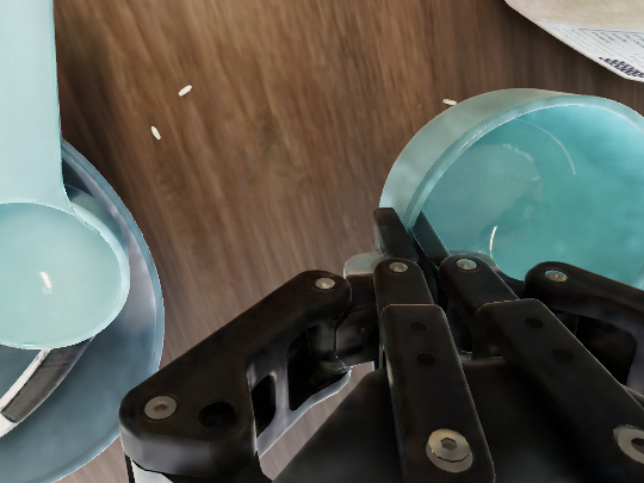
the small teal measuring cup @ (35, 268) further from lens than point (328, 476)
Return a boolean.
true
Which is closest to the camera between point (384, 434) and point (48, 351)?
point (384, 434)
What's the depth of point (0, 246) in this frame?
18.7 centimeters
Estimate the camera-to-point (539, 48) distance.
24.0 centimeters
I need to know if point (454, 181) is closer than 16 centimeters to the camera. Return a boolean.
false
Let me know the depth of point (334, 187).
24.9 centimeters
